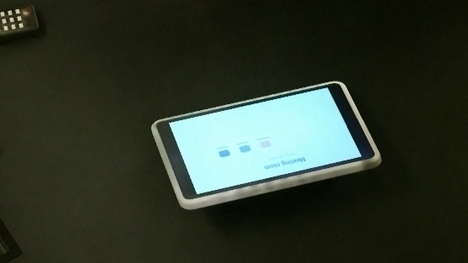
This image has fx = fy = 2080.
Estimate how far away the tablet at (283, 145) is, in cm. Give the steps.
Real size ≈ 26.4 cm
Opposite edges: (167, 172), (366, 127)
Size in the image = √((366 − 167)² + (172 − 127)²) = 204 px
Distance from the camera = focal length × real size / size in the image = 2080 × 26.4 / 204 = 269.2 cm
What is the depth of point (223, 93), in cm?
278.1
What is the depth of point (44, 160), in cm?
272.6
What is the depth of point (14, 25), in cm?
282.5
